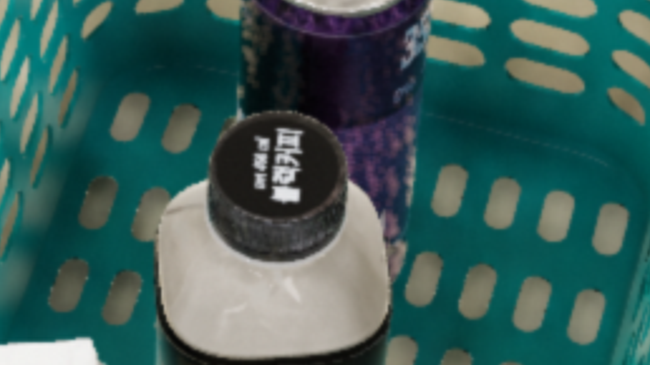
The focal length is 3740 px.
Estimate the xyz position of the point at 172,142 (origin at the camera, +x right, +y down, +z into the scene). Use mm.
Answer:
(-51, -14, 1260)

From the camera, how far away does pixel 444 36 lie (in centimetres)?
124.2

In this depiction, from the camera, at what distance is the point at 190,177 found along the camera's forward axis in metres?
1.246

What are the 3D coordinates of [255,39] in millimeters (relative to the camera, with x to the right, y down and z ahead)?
(-21, -43, 1116)

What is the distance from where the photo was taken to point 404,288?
122.4 centimetres

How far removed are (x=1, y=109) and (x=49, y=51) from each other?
4.9 cm

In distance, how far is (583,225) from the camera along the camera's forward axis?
1243mm

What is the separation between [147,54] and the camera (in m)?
1.267

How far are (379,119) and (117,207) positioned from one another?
0.136 metres

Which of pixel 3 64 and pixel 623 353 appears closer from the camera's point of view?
pixel 623 353

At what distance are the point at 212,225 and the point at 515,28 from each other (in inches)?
10.67

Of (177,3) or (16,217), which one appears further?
(177,3)

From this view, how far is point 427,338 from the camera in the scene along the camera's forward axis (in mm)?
1213

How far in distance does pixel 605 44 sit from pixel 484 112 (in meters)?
0.059

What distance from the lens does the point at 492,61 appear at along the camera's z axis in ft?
4.079

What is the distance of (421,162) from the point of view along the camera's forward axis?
4.119 feet
